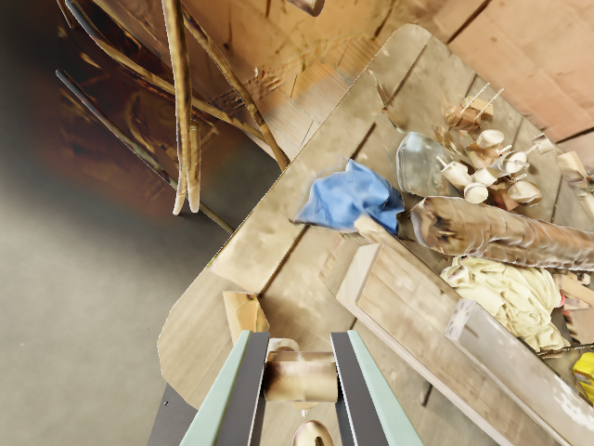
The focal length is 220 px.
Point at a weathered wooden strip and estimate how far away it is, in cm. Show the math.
Pixel: (498, 357)
Edge pixels: (506, 394), (539, 358)
Size in pixels = √((539 - 506)² + (394 - 358)²) = 49 px
True size ≈ 4.5 cm
Distance = focal length · true size / size in pixels = 220 · 4.5 / 49 = 20.2 cm
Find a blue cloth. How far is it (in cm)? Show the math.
Pixel: (362, 200)
Edge pixels: (311, 188), (405, 207)
Size in pixels = √((405 - 311)² + (207 - 188)²) = 96 px
True size ≈ 11.3 cm
Distance = focal length · true size / size in pixels = 220 · 11.3 / 96 = 25.9 cm
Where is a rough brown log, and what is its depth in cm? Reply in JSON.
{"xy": [469, 234], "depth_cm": 22.0}
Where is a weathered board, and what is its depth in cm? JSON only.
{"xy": [409, 314], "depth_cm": 19.3}
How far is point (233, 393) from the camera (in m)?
0.066
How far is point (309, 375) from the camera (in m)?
0.079
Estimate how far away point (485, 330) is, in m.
0.192
